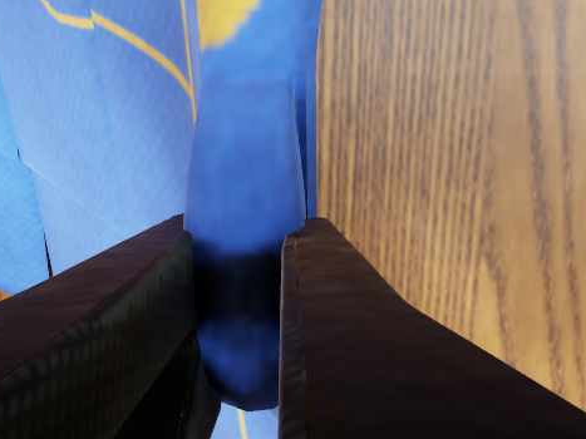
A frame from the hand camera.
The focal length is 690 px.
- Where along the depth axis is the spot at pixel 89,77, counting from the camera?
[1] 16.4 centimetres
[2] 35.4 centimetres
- 1
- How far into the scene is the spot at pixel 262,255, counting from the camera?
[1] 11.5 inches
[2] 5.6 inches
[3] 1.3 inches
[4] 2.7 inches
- 4
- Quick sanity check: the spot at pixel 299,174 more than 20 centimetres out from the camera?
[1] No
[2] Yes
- 1
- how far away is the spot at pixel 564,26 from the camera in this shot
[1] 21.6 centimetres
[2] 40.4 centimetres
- 1
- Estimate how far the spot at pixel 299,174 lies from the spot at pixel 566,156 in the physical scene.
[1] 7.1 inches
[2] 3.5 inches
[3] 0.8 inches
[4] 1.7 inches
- 1
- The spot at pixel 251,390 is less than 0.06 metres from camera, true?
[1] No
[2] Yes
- 1
